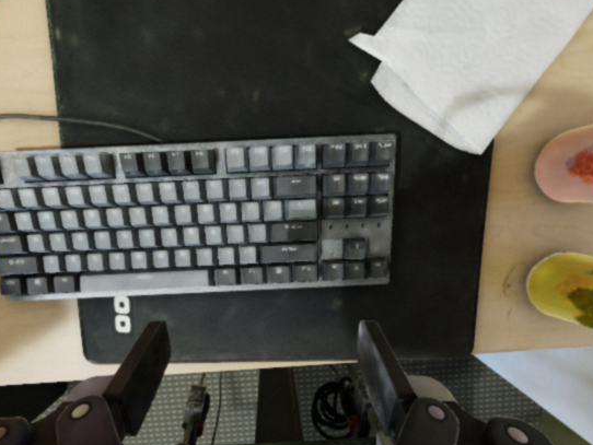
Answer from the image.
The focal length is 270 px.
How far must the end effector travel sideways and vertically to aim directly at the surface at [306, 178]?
Right: 32 mm, then up: 52 mm.

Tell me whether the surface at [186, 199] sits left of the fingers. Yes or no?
Yes.

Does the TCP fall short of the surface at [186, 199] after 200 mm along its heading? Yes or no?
No.

